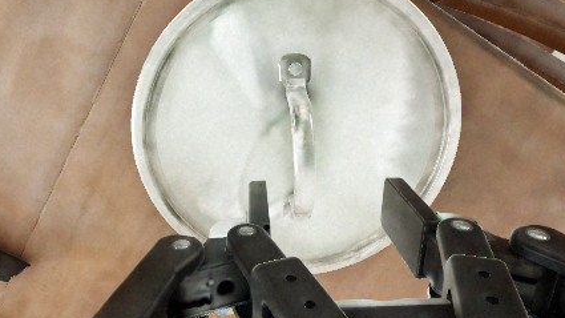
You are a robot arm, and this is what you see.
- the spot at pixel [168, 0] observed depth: 0.250 meters
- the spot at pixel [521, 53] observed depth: 0.423 meters
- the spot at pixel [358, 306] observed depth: 0.096 meters
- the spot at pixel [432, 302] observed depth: 0.098 meters
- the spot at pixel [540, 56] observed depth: 0.426 meters
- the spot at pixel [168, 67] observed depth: 0.227 meters
